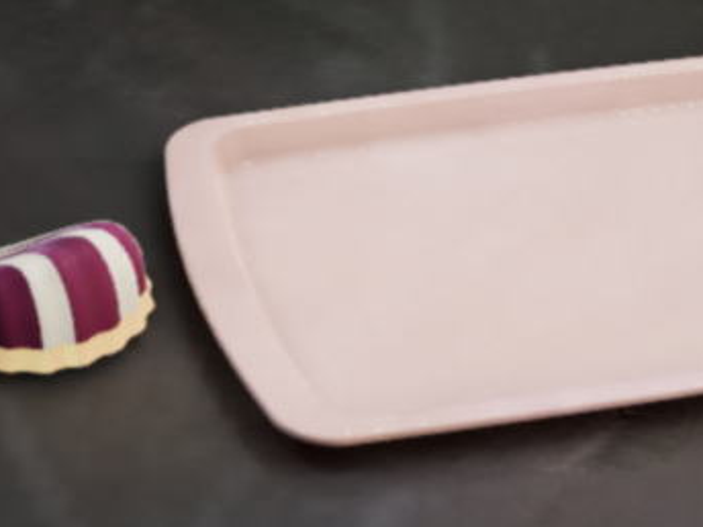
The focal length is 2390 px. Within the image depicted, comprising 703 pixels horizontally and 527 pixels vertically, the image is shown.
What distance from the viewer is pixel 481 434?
1.925 ft

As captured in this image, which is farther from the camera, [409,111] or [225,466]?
[409,111]

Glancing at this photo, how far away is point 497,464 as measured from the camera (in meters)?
0.577

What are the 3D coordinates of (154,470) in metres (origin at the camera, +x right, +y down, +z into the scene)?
(-0.047, 0.050, 0.572)

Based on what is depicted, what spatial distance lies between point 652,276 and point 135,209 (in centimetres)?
14.3

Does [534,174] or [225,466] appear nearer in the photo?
[225,466]

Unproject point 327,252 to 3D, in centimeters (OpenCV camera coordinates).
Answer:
(-0.6, -0.3, 64.3)

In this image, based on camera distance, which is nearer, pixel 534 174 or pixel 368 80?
pixel 534 174

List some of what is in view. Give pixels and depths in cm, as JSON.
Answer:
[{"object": "tray", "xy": [422, 303], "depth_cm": 62.6}]

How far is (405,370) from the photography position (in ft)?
1.977

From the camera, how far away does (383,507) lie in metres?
0.563

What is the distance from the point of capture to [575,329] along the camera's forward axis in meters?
0.618

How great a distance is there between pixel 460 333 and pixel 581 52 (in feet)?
0.510

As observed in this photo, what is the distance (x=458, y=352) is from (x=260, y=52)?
162 mm

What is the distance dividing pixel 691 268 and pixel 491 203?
0.060 meters

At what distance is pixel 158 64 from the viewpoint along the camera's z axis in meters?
0.726

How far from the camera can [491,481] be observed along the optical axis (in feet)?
1.878

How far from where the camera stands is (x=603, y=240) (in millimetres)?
652
